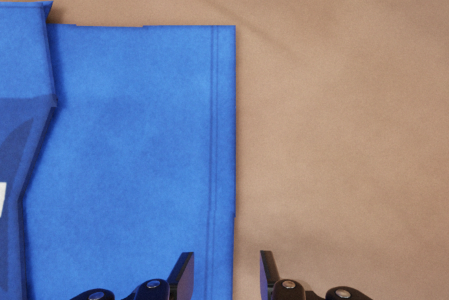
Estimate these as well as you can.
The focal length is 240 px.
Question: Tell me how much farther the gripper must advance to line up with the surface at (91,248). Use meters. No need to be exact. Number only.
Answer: 0.04

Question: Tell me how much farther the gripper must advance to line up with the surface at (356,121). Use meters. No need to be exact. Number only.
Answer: 0.04

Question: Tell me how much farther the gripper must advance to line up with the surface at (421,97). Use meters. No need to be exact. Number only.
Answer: 0.05

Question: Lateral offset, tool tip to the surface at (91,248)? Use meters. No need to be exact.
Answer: left by 0.10

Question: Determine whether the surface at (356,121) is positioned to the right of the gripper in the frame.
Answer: Yes.

